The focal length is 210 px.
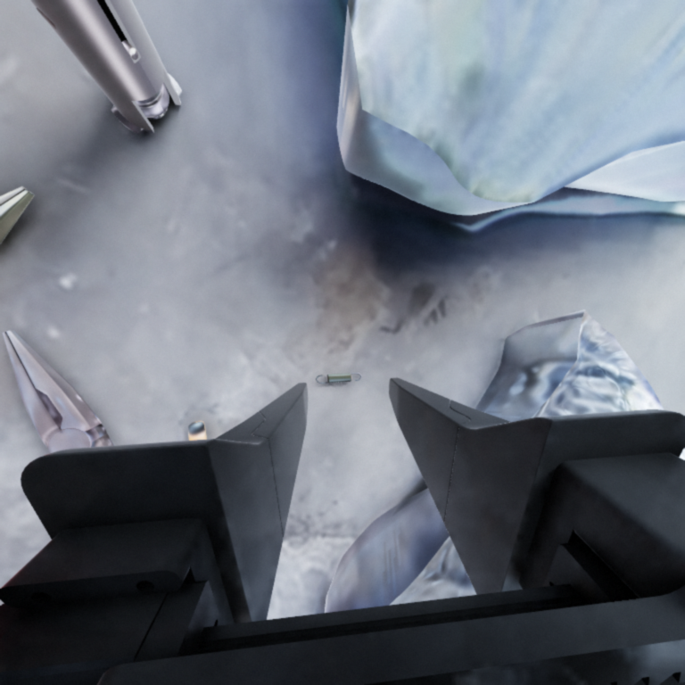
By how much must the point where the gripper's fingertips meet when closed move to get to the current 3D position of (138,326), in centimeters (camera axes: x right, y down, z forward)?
(-11.0, -3.3, 0.2)

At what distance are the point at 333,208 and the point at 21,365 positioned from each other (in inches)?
6.68

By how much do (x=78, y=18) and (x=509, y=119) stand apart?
0.459 feet

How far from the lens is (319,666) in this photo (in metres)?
0.02

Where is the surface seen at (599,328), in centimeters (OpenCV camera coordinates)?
(14.7, -0.8, 12.2)

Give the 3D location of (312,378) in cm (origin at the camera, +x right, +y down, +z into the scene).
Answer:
(-1.9, 2.3, 13.6)

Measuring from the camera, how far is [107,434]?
4.37 inches

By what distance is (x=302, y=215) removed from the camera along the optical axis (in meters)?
0.13

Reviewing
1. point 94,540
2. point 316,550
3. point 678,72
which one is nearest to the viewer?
point 94,540

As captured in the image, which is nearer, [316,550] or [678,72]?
[678,72]

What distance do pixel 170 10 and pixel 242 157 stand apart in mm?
70

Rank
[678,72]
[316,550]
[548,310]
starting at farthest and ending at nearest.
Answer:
[548,310] → [316,550] → [678,72]

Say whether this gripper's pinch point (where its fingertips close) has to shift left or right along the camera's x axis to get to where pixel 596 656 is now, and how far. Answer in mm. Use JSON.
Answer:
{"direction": "right", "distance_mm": 23}

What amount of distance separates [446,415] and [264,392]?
0.335ft

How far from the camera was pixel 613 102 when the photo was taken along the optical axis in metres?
0.07

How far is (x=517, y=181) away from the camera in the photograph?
0.09 metres

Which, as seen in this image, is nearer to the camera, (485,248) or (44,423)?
(44,423)

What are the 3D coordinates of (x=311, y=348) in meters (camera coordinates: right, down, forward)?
(-0.019, 0.004, 0.134)

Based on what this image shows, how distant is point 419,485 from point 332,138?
0.23 meters

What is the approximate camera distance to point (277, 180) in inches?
4.78

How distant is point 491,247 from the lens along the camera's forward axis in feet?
0.51

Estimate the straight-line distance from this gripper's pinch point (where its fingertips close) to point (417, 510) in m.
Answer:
0.09

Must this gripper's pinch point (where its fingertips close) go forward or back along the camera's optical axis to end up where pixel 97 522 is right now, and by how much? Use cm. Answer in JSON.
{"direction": "back", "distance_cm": 7.4}

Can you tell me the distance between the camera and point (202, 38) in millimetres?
109

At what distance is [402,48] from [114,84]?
0.372ft

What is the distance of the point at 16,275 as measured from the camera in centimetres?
9.9

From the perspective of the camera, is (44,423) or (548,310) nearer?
(44,423)
